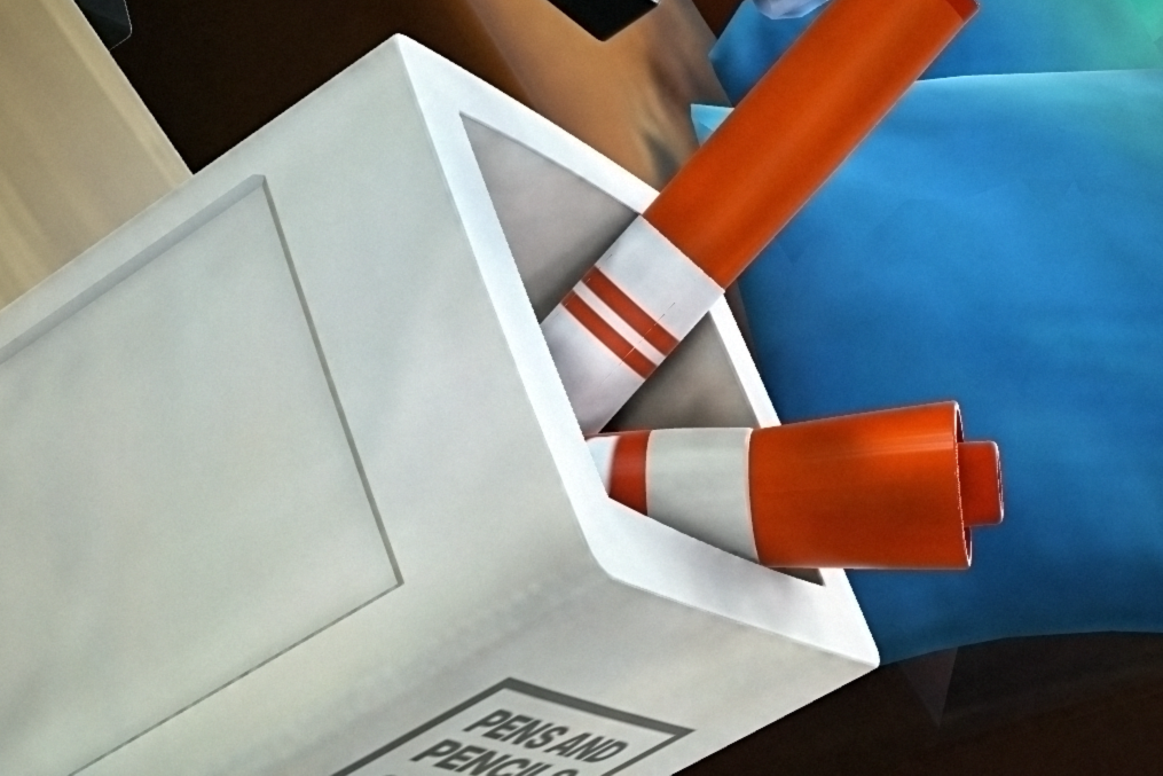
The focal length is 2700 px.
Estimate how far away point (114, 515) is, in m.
0.295
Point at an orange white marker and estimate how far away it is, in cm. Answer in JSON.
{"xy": [633, 277], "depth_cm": 31.9}
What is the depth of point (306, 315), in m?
0.287
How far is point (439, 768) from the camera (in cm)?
29.2
